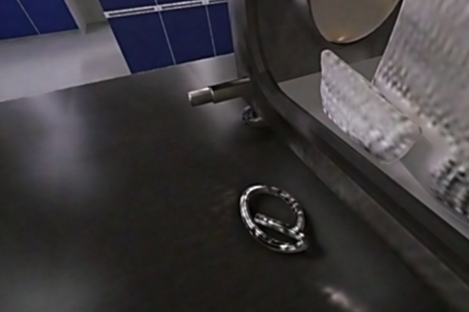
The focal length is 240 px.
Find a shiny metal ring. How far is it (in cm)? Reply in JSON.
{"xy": [267, 222], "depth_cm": 16.3}
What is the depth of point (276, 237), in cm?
17.0
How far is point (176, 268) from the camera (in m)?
0.156
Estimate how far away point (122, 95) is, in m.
0.335
